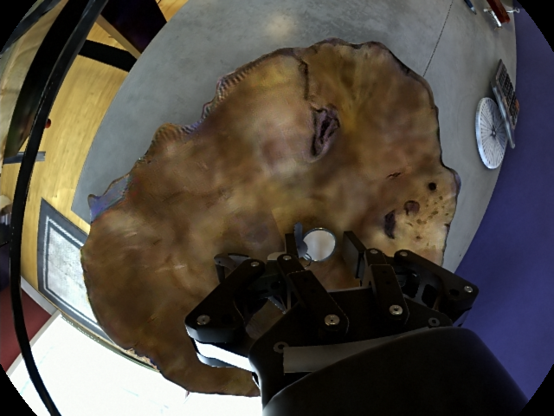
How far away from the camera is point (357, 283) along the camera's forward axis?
161mm

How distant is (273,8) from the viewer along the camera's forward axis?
130 mm

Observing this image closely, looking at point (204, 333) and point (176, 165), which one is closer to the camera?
point (204, 333)

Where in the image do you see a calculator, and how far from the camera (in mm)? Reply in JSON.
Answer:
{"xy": [505, 113], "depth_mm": 162}

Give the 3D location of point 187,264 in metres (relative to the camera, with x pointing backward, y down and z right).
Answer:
(-0.157, 0.044, -0.070)

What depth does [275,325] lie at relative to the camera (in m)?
0.075

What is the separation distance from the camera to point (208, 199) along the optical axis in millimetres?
145

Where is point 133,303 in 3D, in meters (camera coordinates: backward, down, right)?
(-0.135, 0.075, -0.112)

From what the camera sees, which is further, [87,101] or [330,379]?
[87,101]

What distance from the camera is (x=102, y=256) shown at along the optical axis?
0.379 feet

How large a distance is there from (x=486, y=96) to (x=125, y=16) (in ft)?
1.917

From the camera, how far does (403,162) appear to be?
5.56 inches

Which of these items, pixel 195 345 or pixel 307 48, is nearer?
pixel 195 345

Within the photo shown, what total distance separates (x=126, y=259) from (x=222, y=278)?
0.074 m

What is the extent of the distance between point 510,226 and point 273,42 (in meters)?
0.389

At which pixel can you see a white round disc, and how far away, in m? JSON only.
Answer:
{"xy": [490, 157], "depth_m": 0.195}

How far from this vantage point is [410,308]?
0.074 m

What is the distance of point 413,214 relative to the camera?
0.492ft

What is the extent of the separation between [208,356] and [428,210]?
0.176m
